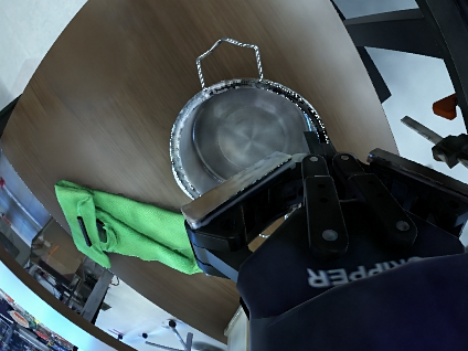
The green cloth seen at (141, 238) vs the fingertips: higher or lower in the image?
lower
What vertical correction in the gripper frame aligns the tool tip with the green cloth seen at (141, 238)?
down 14.3 cm
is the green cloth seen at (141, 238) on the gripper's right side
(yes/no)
no
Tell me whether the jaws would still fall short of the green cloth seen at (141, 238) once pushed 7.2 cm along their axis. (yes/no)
no
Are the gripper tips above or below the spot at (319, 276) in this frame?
above
